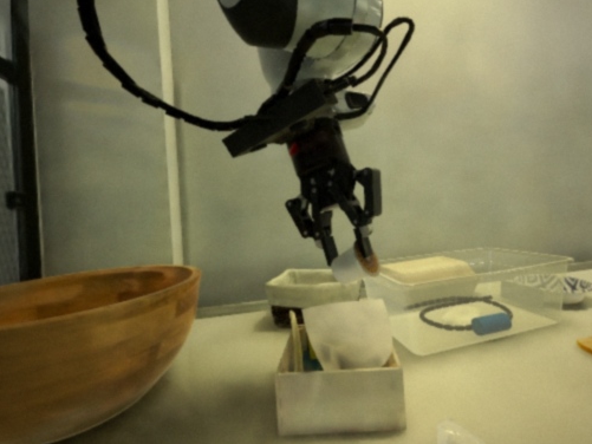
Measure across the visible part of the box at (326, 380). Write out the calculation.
Physical size ≈ 13.1 cm
Edge pixels: (275, 383), (402, 377)
Apparent size = √((402 − 275)² + (383 − 377)²) = 127 px
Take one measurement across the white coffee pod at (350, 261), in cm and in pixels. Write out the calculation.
Physical size ≈ 6.1 cm
Edge pixels: (330, 267), (376, 255)
Apparent size = √((376 − 330)² + (267 − 255)²) = 48 px
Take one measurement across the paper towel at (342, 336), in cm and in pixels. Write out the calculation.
Physical size ≈ 10.5 cm
Edge pixels: (309, 340), (392, 331)
Apparent size = √((392 − 309)² + (340 − 331)²) = 83 px
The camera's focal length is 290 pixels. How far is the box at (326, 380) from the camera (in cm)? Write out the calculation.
Distance from the camera = focal length × physical size / apparent size = 290 × 13.1 / 127 = 29.9 cm
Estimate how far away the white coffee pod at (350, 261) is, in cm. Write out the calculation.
Distance from the camera = focal length × physical size / apparent size = 290 × 6.1 / 48 = 36.9 cm
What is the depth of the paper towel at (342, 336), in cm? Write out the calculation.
Distance from the camera = focal length × physical size / apparent size = 290 × 10.5 / 83 = 36.7 cm
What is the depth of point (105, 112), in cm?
63.2
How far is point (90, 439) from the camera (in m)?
0.314
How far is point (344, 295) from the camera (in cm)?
55.1
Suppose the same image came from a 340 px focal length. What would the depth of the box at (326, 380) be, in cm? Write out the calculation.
Distance from the camera = focal length × physical size / apparent size = 340 × 13.1 / 127 = 35.1 cm
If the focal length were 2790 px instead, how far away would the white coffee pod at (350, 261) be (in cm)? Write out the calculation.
Distance from the camera = focal length × physical size / apparent size = 2790 × 6.1 / 48 = 354.6 cm
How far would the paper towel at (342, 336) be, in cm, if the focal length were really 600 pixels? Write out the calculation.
Distance from the camera = focal length × physical size / apparent size = 600 × 10.5 / 83 = 75.9 cm
